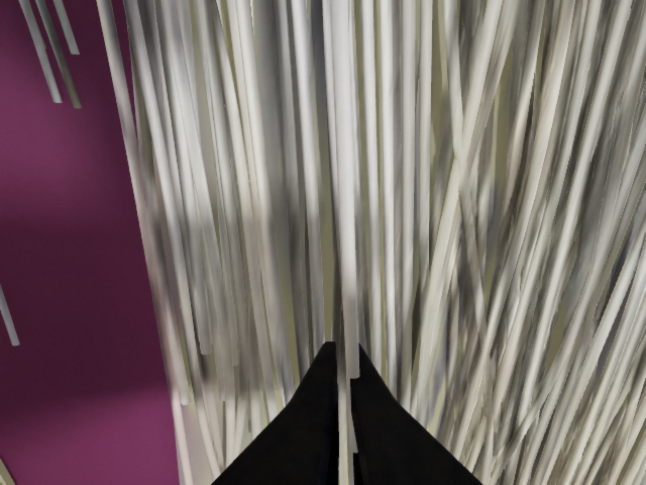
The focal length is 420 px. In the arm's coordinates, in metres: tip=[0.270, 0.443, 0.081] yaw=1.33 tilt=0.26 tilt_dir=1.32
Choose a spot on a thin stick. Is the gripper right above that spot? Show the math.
Thin stick: pixel (40, 5)
Going straight down, the gripper lands at: (320, 306)
Error right in the picture ≈ -0.057 m
Error up in the picture ≈ 0.088 m
Picture right, in the arm's axes = (cos(yaw), sin(yaw)) = (cos(1.33), sin(1.33)) = (0.238, 0.971)
Picture up, in the arm's axes = (-sin(yaw), cos(yaw)) = (-0.971, 0.238)
Move = error right × picture right + error up × picture up = -0.057 × (0.238, 0.971) + 0.088 × (-0.971, 0.238) = (-0.099, -0.034) m
Target = tip + move = (0.270, 0.443) + (-0.099, -0.034) = (0.171, 0.409) m
Length of the move = √((-0.099)² + (-0.034)²) = 0.105 m
Lined up (within 0.02 m)? 0.105 ≥ 0.02, so no
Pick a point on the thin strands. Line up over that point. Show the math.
Thin strands: pixel (386, 190)
Going straight down, the gripper lands at: (320, 306)
Error right in the picture ≈ 0.016 m
Error up in the picture ≈ 0.042 m
Picture right, in the arm's axes = (cos(yaw), sin(yaw)) = (cos(1.33), sin(1.33)) = (0.238, 0.971)
Picture up, in the arm's axes = (-sin(yaw), cos(yaw)) = (-0.971, 0.238)
Move = error right × picture right + error up × picture up = 0.016 × (0.238, 0.971) + 0.042 × (-0.971, 0.238) = (-0.037, 0.026) m
Target = tip + move = (0.270, 0.443) + (-0.037, 0.026) = (0.233, 0.469) m
Length of the move = √((-0.037)² + 0.026²) = 0.045 m
Lined up already (within 0.02 m)? 0.045 ≥ 0.02, so no
